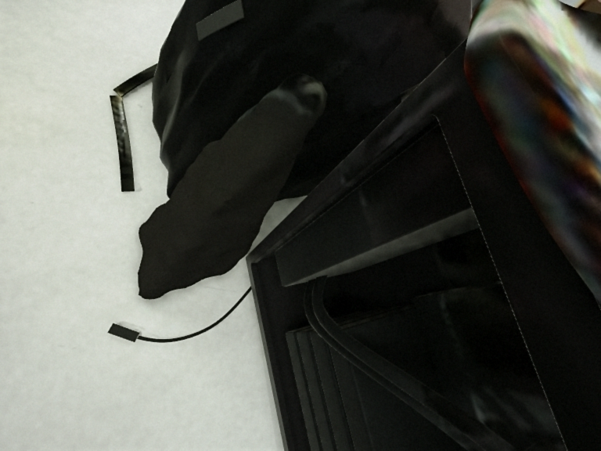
What's the camera depth reading for pixel (404, 84)? A rough figure will do. 0.33 metres
Pixel (327, 119) is how far from the camera? A rough figure will do. 0.35 metres
Give me the depth of pixel (102, 136). A rough figure will do. 0.49 metres
Between pixel (102, 136) and pixel (202, 4), what's the distance? A rough figure will do. 0.26 metres
